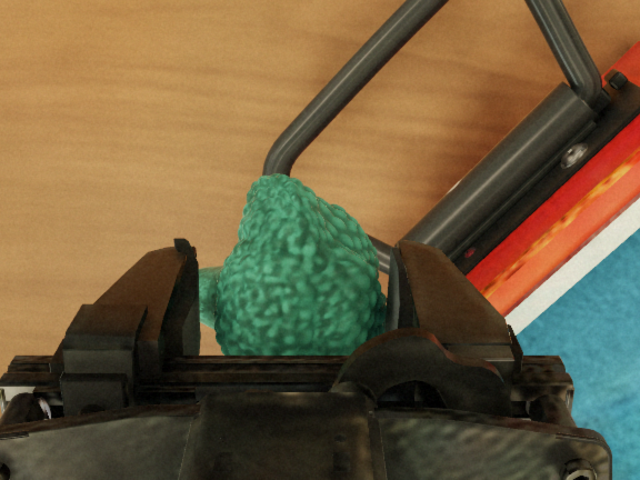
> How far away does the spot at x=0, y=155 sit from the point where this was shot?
12.3 inches
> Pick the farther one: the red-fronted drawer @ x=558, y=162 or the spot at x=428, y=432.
The red-fronted drawer @ x=558, y=162
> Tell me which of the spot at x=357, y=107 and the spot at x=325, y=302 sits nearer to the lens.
The spot at x=325, y=302
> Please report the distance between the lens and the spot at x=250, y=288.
6.5 inches
